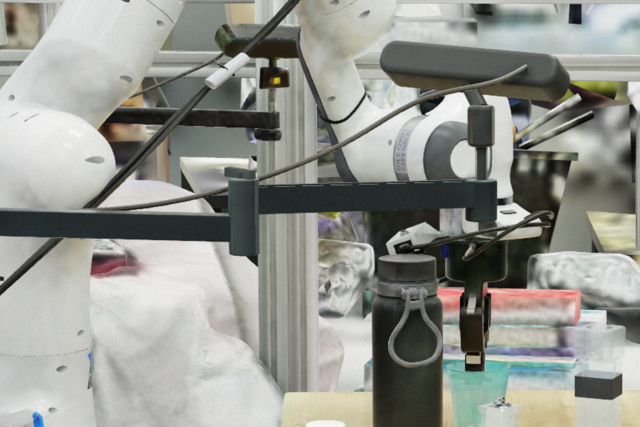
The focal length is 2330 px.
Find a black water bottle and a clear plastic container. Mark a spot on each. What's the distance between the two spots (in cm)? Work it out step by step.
Black water bottle: at (419, 335), depth ≈ 266.4 cm
Clear plastic container: at (598, 365), depth ≈ 268.6 cm
Gap in the image plane ≈ 21.0 cm
Depth gap = 268.6 - 266.4 = 2.2 cm
Straight-line distance = sqrt(gap in the image plane^2 + depth gap^2) = sqrt(21.0^2 + 2.2^2) = 21.1 cm
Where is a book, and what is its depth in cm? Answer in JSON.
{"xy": [500, 351], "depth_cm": 328.4}
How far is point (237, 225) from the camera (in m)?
1.94
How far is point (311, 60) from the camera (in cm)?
265.4
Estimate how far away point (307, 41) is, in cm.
261.9
